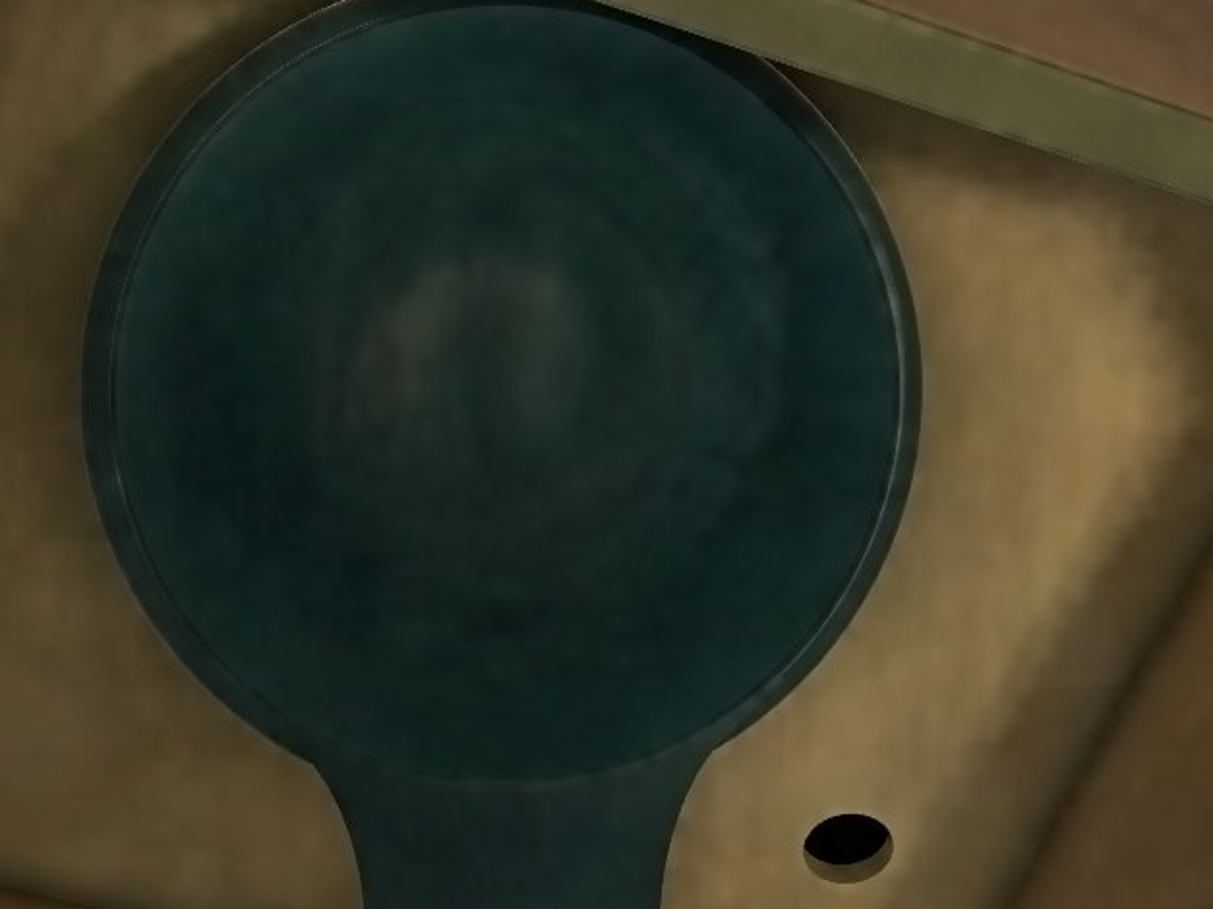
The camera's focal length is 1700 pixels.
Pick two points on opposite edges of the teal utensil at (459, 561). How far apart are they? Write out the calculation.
Real size ≈ 5.5 cm
Edges: (79, 409), (790, 694)
Size in pixels = √((790 − 79)² + (694 − 409)²) = 766 px
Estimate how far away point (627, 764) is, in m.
0.126
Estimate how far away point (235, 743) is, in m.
0.175
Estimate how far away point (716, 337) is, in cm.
14.7
